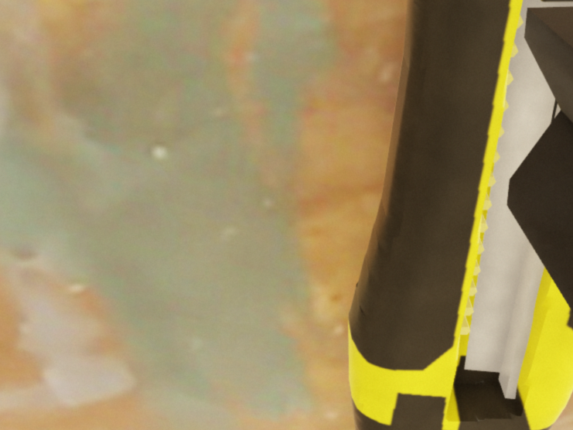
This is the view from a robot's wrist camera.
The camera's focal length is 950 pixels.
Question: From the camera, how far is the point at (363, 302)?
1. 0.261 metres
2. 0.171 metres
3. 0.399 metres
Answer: 2

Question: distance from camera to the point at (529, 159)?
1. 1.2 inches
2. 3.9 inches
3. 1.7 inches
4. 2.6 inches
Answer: 2

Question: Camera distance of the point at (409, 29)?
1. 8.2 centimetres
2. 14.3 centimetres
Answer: 2

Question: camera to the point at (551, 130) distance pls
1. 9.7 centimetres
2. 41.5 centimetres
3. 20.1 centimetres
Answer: 1

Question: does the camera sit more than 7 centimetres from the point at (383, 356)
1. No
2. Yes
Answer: 2

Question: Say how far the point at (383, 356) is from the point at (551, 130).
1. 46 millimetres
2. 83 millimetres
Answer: 2

